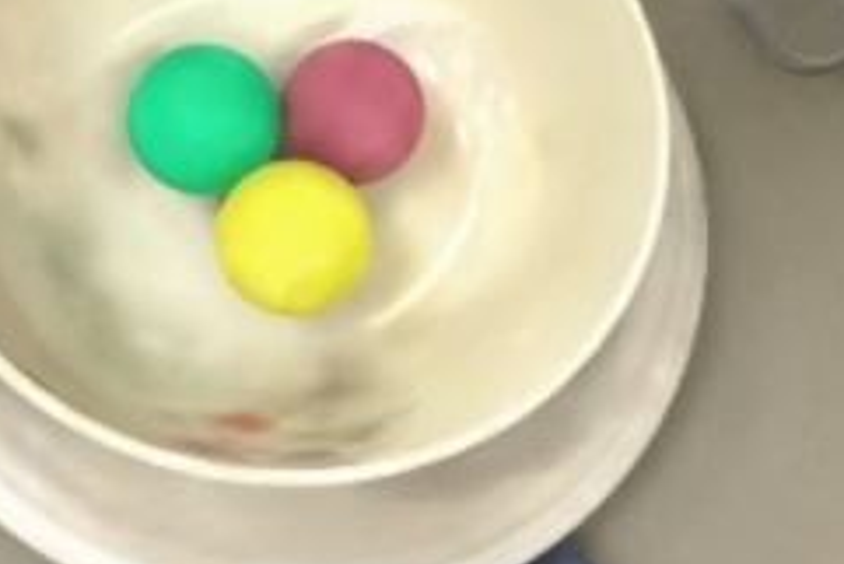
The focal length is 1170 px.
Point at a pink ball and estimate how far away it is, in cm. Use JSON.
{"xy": [351, 106], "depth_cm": 29.3}
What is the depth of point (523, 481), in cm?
29.6
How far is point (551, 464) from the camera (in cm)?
29.8
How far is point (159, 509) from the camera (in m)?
0.28
